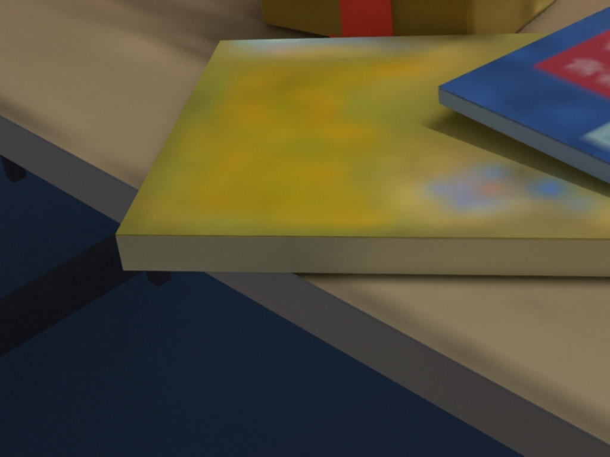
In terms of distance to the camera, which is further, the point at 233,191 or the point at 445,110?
the point at 445,110

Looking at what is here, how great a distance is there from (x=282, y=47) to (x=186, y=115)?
6.6 centimetres

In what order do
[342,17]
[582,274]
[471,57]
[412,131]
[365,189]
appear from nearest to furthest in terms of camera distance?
[582,274] < [365,189] < [412,131] < [471,57] < [342,17]

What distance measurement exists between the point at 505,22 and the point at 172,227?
0.204 m

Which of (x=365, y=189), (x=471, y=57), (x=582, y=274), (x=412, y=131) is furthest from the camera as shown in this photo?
(x=471, y=57)

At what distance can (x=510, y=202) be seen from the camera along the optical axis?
45.4 centimetres

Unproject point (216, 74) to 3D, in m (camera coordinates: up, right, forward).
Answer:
(0.066, -0.038, 0.556)

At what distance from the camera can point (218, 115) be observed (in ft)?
1.726

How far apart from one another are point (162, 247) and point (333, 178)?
6.8 centimetres

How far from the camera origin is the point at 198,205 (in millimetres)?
472

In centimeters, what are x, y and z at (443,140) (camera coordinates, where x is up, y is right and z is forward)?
(3.3, 5.2, 49.2)

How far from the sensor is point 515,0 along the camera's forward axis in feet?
1.916

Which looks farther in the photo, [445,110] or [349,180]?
[445,110]

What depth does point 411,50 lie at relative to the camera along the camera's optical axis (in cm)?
55.6

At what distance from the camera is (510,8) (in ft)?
1.909

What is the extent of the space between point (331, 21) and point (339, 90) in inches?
3.16

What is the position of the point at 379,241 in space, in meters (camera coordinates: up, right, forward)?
(-0.005, 0.025, 0.446)

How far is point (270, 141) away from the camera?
0.504m

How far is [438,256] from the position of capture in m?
0.446

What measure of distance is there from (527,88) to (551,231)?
0.078m

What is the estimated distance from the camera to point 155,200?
478mm

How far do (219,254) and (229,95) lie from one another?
0.335 feet
